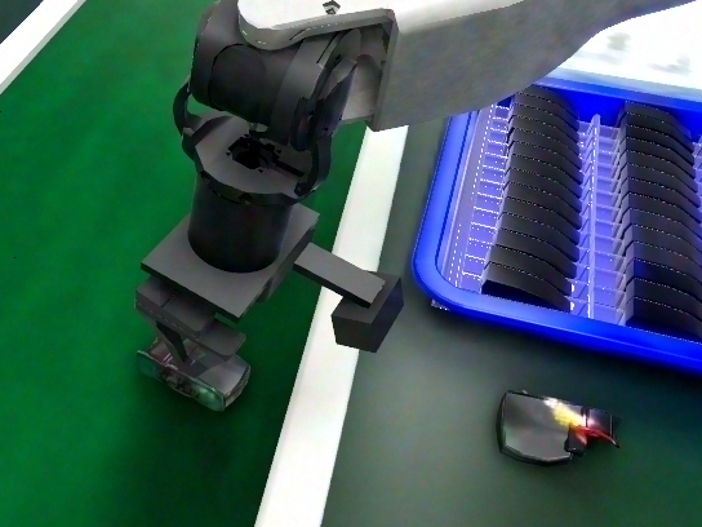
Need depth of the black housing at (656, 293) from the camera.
Roughly 61.0 centimetres
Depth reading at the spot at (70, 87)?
Roughly 80.6 centimetres
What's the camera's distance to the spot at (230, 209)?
Roughly 39.7 centimetres
